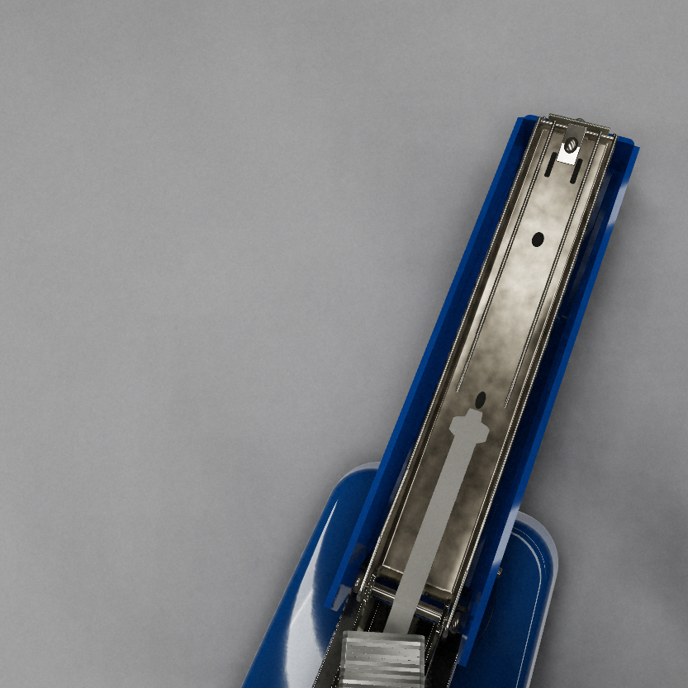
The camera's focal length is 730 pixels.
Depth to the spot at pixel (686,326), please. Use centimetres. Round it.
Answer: Roughly 17 centimetres.
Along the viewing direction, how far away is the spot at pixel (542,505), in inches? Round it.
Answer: Depth: 6 inches.
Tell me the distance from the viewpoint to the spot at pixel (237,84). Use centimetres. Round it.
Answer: It's about 21 centimetres away.
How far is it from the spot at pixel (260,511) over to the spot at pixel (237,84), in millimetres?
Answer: They're about 118 millimetres apart.
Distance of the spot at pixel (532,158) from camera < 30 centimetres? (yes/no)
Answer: yes
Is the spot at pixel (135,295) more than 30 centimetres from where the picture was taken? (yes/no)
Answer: no
